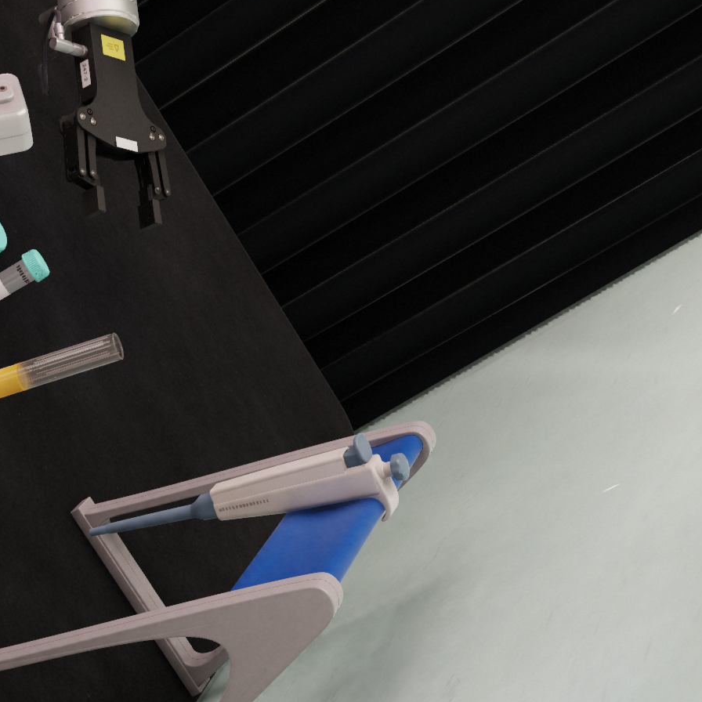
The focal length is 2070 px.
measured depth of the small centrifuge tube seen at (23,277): 1.42 meters.
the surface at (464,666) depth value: 1.28 meters.
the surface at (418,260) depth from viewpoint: 2.13 meters.
